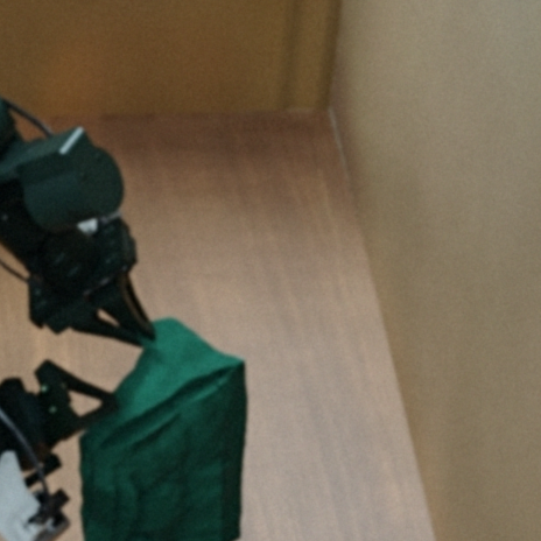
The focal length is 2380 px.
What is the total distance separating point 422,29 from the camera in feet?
7.743

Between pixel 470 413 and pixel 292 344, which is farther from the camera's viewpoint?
pixel 292 344

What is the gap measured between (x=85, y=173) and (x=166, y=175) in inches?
33.91

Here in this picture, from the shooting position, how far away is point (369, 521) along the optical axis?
235.8 centimetres

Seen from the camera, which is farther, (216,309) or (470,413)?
(216,309)

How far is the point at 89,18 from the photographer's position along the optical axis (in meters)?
2.742

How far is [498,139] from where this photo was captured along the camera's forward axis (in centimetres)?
206.2

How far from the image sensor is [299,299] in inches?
102.67

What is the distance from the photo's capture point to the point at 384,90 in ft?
8.393

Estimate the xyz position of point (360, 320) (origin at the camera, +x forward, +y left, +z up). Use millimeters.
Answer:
(2589, -98, -54)

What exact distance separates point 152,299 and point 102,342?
90 mm

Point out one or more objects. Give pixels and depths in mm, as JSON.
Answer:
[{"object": "green cloth", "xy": [150, 468], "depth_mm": 2043}]

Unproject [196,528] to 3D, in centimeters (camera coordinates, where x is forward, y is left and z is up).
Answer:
(215.4, 6.7, -23.4)

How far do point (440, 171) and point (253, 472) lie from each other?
364 millimetres

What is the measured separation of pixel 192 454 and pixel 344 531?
0.317 m

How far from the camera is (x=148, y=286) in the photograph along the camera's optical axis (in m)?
2.604

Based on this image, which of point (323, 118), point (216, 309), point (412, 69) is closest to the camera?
point (412, 69)

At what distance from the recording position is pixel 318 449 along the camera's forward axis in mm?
2430
